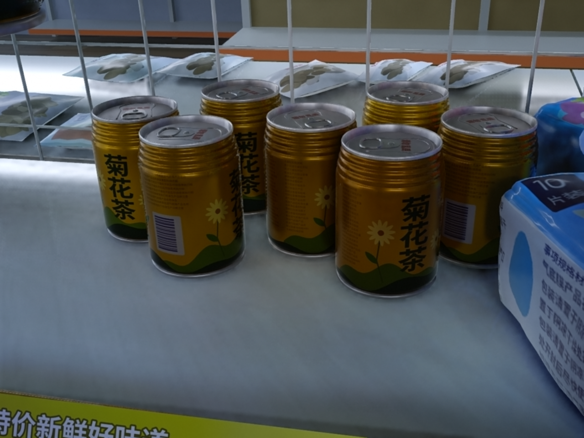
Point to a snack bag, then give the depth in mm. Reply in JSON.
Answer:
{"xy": [319, 80], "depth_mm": 716}

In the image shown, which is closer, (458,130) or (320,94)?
(458,130)

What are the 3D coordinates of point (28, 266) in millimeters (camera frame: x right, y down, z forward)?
(-177, 32, 442)

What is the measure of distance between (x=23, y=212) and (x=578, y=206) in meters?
0.401

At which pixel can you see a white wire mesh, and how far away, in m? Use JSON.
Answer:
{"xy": [540, 17], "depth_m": 0.470}

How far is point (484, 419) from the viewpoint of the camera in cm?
30.4

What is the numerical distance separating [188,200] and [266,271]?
7.2 centimetres

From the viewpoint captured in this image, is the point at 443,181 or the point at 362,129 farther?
the point at 362,129

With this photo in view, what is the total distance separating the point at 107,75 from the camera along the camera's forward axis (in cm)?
77.7

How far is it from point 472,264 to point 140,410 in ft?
0.740

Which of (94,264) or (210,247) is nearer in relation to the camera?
(210,247)

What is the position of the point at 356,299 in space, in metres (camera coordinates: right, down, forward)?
(0.038, 0.048, 0.396)

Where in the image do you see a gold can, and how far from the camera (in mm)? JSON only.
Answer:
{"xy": [190, 177], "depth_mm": 389}

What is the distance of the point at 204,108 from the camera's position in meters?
0.477

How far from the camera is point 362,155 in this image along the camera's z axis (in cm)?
36.3

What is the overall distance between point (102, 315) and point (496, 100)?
19.26 inches

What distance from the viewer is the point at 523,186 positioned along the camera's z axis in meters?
0.348

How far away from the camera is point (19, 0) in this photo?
15.4 cm

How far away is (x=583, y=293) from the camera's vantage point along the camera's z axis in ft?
0.919

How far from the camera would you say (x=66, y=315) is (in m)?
0.388
